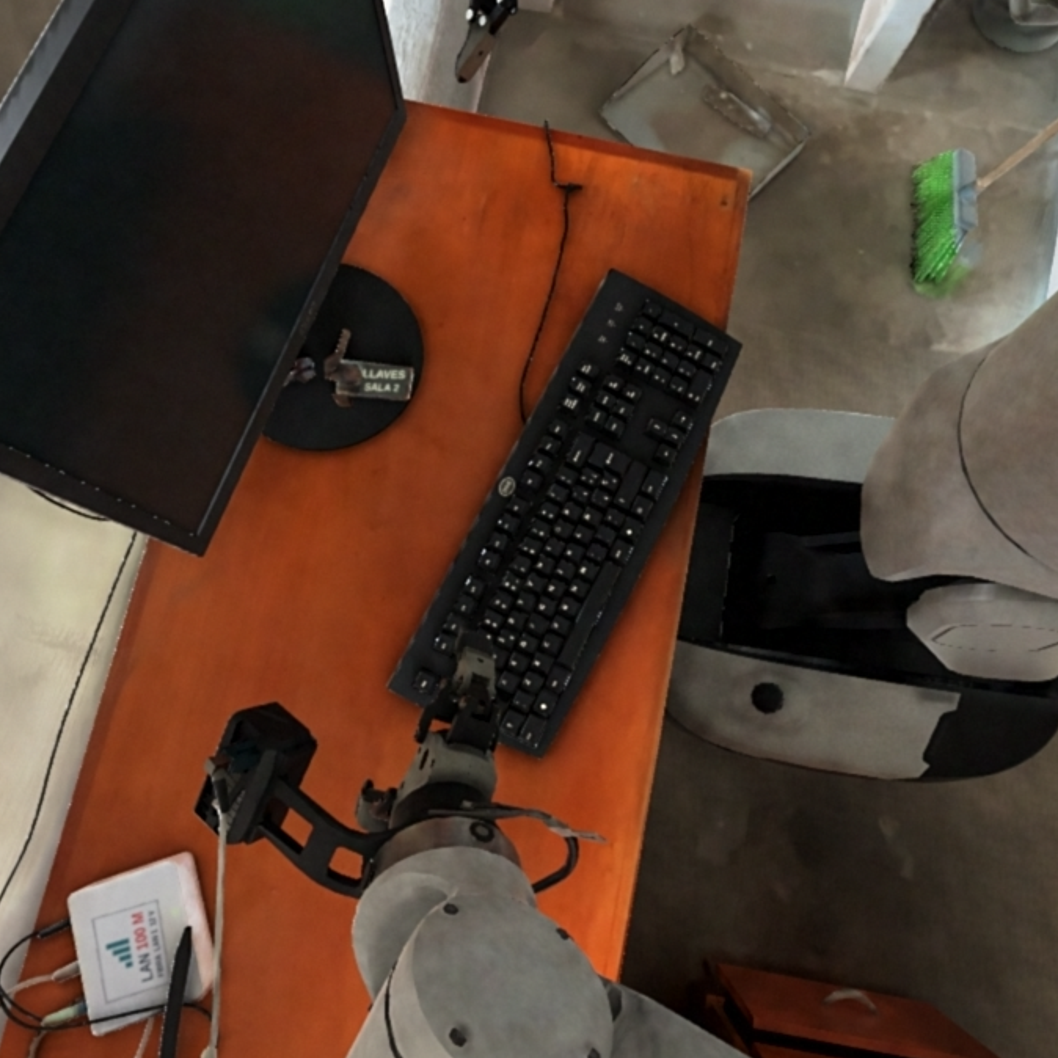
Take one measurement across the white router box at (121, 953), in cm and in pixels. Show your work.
True span ≈ 10.8 cm
Opposite edges: (108, 877), (132, 1010)
Span in the image = sqrt((132 - 108)^2 + (1010 - 877)^2) = 135 px
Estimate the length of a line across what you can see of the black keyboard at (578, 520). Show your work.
True span ≈ 16.1 cm
Opposite edges: (497, 477), (648, 557)
Span in the image = sqrt((648 - 497)^2 + (557 - 477)^2) = 171 px
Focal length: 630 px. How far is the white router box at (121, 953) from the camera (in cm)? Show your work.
Depth = focal length * true span / span in the image = 630 * 10.8 / 135 = 50.4 cm
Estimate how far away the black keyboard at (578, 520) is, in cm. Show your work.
Depth = focal length * true span / span in the image = 630 * 16.1 / 171 = 59.3 cm
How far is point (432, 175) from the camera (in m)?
0.668
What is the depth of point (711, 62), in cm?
153.5
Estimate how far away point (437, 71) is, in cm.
117.8
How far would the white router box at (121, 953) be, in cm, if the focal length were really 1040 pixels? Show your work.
Depth = focal length * true span / span in the image = 1040 * 10.8 / 135 = 83.2 cm
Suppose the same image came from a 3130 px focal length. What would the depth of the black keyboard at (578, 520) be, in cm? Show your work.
Depth = focal length * true span / span in the image = 3130 * 16.1 / 171 = 294.7 cm
